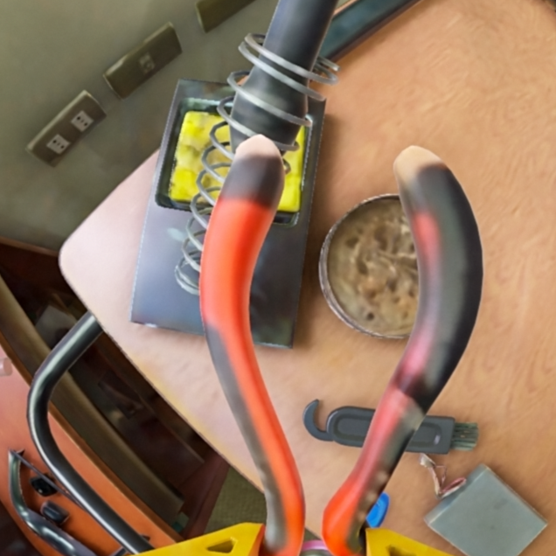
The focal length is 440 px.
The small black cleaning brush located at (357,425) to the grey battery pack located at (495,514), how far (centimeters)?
8.9 cm.
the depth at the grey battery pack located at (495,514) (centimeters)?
18.0 cm.
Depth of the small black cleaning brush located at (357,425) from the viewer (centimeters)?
19.0 cm.
